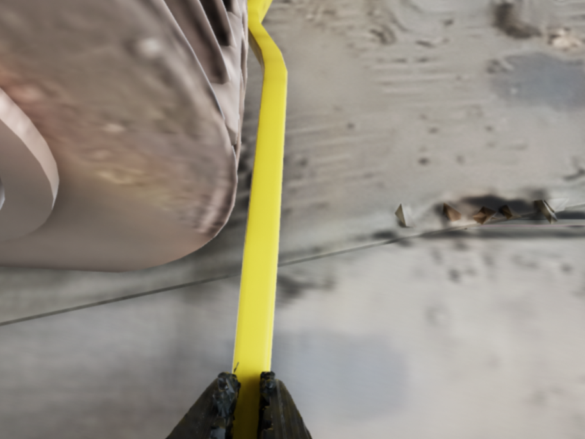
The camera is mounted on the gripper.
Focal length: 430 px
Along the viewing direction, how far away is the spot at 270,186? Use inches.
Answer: ~4.5 inches.
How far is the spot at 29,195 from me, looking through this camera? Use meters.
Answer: ~0.078 meters.
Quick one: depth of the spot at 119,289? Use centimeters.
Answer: ~12.1 centimeters.
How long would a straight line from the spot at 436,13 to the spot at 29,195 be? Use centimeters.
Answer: ~17.6 centimeters.
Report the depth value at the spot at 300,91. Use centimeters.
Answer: ~16.1 centimeters.
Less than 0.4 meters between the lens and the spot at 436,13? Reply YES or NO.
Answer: YES.
